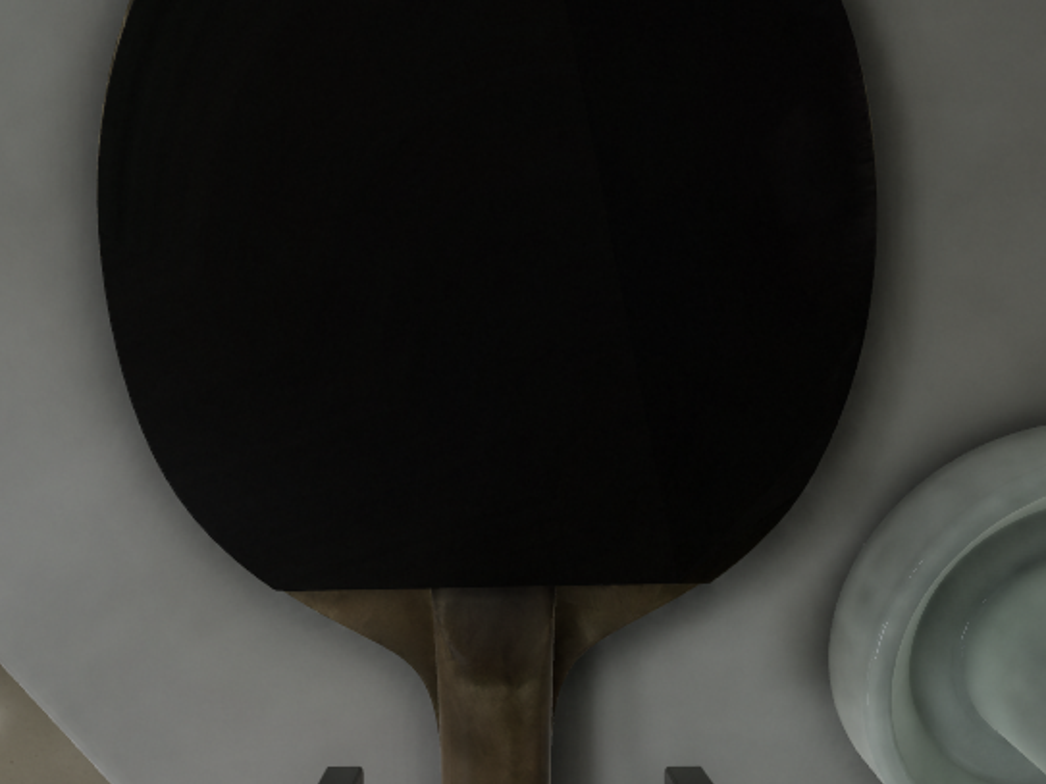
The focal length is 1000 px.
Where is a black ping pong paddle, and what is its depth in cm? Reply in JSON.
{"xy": [395, 85], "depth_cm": 18.7}
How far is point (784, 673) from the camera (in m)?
0.237
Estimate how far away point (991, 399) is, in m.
0.216
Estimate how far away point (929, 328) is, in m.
0.211
